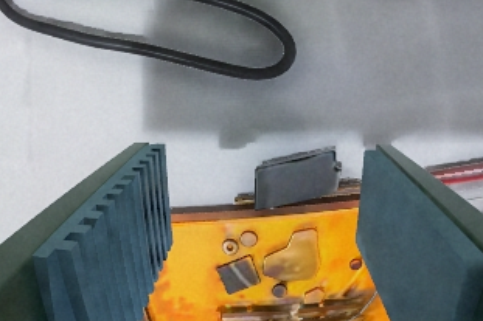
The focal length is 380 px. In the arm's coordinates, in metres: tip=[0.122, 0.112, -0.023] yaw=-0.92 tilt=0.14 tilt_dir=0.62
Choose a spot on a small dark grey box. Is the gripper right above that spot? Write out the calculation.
Small dark grey box: at (289, 177)
Spot straight below the gripper: (261, 158)
Offset right in the picture ≈ 0.009 m
Offset up in the picture ≈ -0.006 m
Picture right, in the arm's axes = (cos(yaw), sin(yaw)) = (cos(-0.92), sin(-0.92)) = (0.606, -0.796)
Picture up, in the arm's axes = (-sin(yaw), cos(yaw)) = (0.796, 0.606)
Move = offset right * picture right + offset up * picture up = 0.009 * (0.606, -0.796) + (-0.006) * (0.796, 0.606) = (0.001, -0.011) m
Goal = tip + move = (0.122, 0.112) + (0.001, -0.011) = (0.123, 0.101) m
Distance to move = sqrt(0.001^2 + (-0.011)^2) = 0.011 m
Lined up (within 0.02 m)? 0.011 < 0.02, so yes
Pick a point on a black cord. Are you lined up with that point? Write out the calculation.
Black cord: at (64, 33)
Spot straight below the gripper: (261, 158)
Offset right in the picture ≈ -0.071 m
Offset up in the picture ≈ 0.045 m
Picture right, in the arm's axes = (cos(yaw), sin(yaw)) = (cos(-0.92), sin(-0.92)) = (0.606, -0.796)
Picture up, in the arm's axes = (-sin(yaw), cos(yaw)) = (0.796, 0.606)
Move = offset right * picture right + offset up * picture up = -0.071 * (0.606, -0.796) + 0.045 * (0.796, 0.606) = (-0.007, 0.084) m
Goal = tip + move = (0.122, 0.112) + (-0.007, 0.084) = (0.115, 0.196) m
Distance to move = sqrt((-0.007)^2 + 0.084^2) = 0.084 m
Lined up (within 0.02 m)? 0.084 >= 0.02, so no
